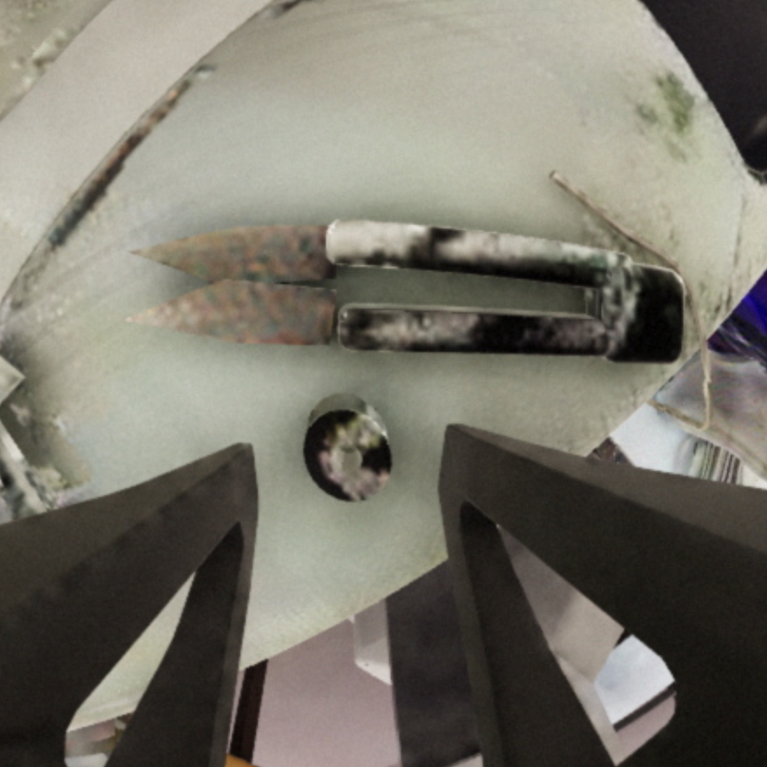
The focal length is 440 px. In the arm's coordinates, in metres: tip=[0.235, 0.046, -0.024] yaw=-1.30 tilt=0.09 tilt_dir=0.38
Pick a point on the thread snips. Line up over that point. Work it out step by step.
Thread snips: at (248, 312)
Spot straight below the gripper: (348, 447)
Error right in the picture ≈ -0.017 m
Error up in the picture ≈ 0.026 m
Picture right, in the arm's axes = (cos(yaw), sin(yaw)) = (cos(-1.30), sin(-1.30)) = (0.267, -0.964)
Picture up, in the arm's axes = (-sin(yaw), cos(yaw)) = (0.964, 0.267)
Move = error right × picture right + error up × picture up = -0.017 × (0.267, -0.964) + 0.026 × (0.964, 0.267) = (0.021, 0.023) m
New position = tip + move = (0.235, 0.046) + (0.021, 0.023) = (0.256, 0.069) m
Length of the move = √(0.021² + 0.023²) = 0.031 m
Lined up before moving (within 0.02 m)? 0.031 ≥ 0.02, so no
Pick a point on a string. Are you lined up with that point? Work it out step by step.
String: at (572, 192)
Spot straight below the gripper: (348, 447)
Error right in the picture ≈ 0.042 m
Error up in the picture ≈ 0.050 m
Picture right, in the arm's axes = (cos(yaw), sin(yaw)) = (cos(-1.30), sin(-1.30)) = (0.267, -0.964)
Picture up, in the arm's axes = (-sin(yaw), cos(yaw)) = (0.964, 0.267)
Move = error right × picture right + error up × picture up = 0.042 × (0.267, -0.964) + 0.050 × (0.964, 0.267) = (0.059, -0.027) m
New position = tip + move = (0.235, 0.046) + (0.059, -0.027) = (0.294, 0.019) m
Length of the move = √(0.059² + (-0.027)²) = 0.065 m
Lined up (within 0.02 m)? 0.065 ≥ 0.02, so no
